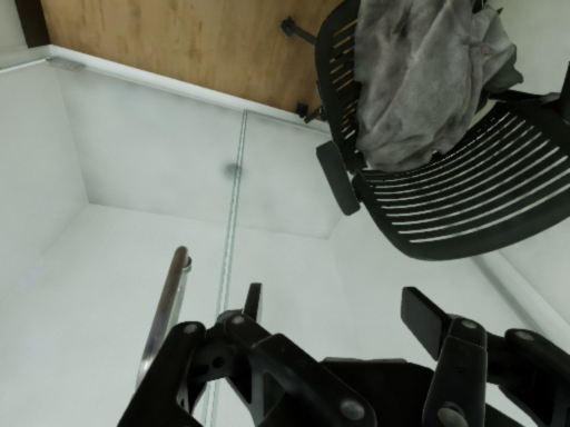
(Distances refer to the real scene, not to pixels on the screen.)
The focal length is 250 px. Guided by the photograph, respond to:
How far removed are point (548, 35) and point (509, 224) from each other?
0.579 metres

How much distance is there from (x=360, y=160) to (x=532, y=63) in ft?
1.763

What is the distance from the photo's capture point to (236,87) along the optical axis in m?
1.114

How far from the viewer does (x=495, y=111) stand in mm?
679

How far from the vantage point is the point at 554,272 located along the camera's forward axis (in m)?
0.591

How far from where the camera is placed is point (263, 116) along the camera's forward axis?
1170mm

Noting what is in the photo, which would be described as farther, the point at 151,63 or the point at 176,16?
the point at 151,63

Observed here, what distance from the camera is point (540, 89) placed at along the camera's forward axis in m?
0.684

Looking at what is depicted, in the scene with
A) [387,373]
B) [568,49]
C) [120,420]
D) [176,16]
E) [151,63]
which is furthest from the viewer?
[151,63]

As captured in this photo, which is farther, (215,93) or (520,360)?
(215,93)

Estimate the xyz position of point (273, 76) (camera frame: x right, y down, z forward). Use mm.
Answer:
(-52, -611, 1097)

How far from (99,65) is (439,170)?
4.359ft

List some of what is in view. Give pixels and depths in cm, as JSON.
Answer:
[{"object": "grey towel", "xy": [452, 49], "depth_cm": 52.9}, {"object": "black office chair", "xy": [530, 222], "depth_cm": 54.3}]

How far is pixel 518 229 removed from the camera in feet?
1.813

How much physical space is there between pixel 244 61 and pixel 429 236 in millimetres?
986

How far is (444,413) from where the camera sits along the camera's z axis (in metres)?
0.061

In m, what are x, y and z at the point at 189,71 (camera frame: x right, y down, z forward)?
(-0.408, -0.609, 1.060)

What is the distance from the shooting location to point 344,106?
2.434ft
